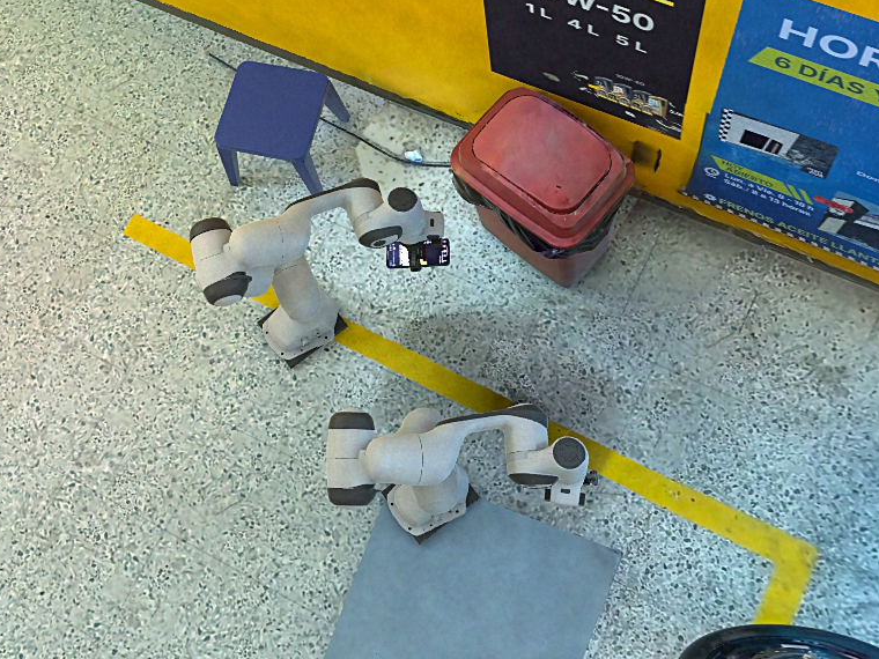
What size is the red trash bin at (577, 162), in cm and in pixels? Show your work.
True span: about 40.0 cm
Edge pixels: (481, 117), (606, 216)
Apparent span = sqrt((606 - 481)^2 + (216 - 117)^2) = 159 px
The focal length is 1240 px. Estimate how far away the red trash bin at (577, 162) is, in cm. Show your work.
Depth = focal length * true span / apparent span = 1240 * 40.0 / 159 = 311.9 cm
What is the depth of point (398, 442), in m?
2.669
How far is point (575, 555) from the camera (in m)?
3.210
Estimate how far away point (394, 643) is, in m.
3.202
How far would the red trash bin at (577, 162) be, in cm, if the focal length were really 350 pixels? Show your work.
Depth = focal length * true span / apparent span = 350 * 40.0 / 159 = 88.1 cm
